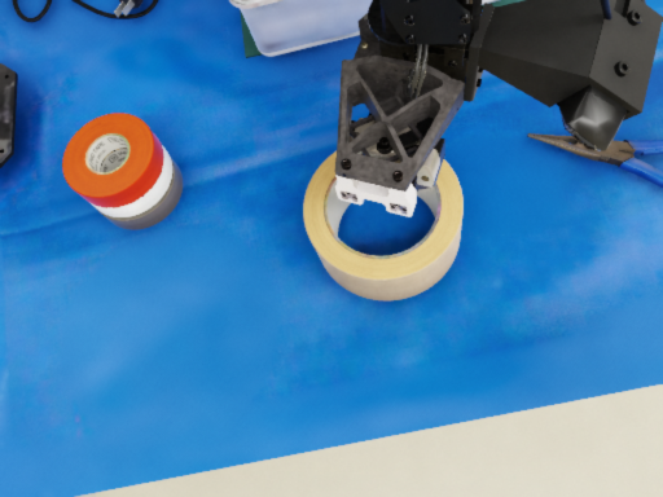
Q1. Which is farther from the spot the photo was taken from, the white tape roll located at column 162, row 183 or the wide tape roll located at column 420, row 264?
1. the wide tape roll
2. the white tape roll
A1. 2. the white tape roll

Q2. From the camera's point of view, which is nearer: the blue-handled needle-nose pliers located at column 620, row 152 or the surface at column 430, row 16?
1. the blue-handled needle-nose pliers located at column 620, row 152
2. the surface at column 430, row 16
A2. 2. the surface at column 430, row 16

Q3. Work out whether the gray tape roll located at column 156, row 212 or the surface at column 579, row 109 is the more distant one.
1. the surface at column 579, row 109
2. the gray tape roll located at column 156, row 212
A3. 2. the gray tape roll located at column 156, row 212

